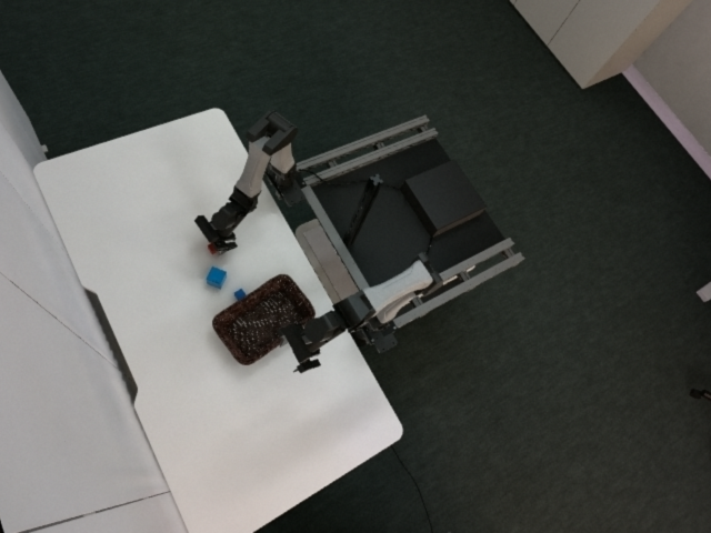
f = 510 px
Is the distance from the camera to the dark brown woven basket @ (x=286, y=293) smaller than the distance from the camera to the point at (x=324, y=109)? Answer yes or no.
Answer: Yes.
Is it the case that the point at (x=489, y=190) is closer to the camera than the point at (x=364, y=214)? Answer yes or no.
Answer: No.
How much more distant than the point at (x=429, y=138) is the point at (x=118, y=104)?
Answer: 0.66 m.
